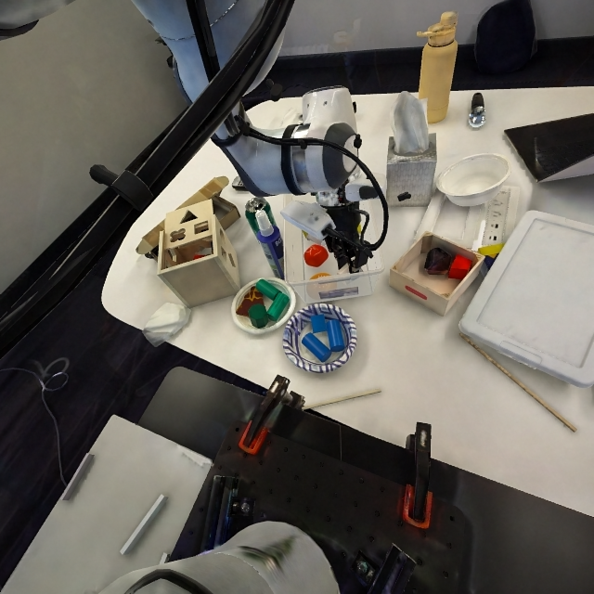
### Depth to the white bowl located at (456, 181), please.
roughly 81.4 centimetres

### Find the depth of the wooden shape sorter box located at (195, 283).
roughly 73.4 centimetres

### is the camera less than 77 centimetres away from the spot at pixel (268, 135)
yes

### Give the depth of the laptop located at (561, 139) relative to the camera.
roughly 83.7 centimetres

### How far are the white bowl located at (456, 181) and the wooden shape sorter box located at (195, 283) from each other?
roughly 68.9 centimetres

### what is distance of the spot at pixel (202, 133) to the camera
roughly 11.3 centimetres

